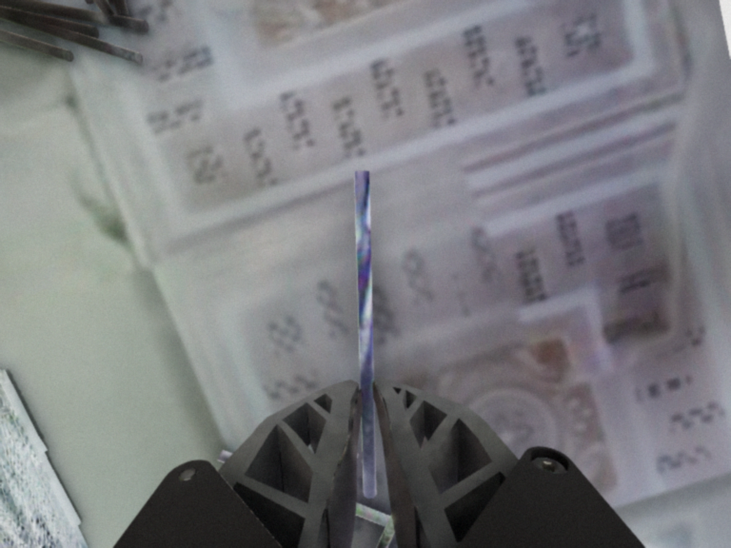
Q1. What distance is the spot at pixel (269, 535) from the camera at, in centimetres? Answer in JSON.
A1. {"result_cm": 4.5}

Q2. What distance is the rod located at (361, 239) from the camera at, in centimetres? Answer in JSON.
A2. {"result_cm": 10.9}

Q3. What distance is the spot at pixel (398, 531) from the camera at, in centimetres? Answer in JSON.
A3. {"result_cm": 6.8}

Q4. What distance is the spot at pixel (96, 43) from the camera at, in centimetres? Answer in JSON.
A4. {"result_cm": 14.4}

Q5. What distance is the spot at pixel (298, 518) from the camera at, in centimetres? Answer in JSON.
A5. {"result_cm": 5.7}

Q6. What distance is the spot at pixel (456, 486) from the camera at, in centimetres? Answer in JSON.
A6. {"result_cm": 6.1}

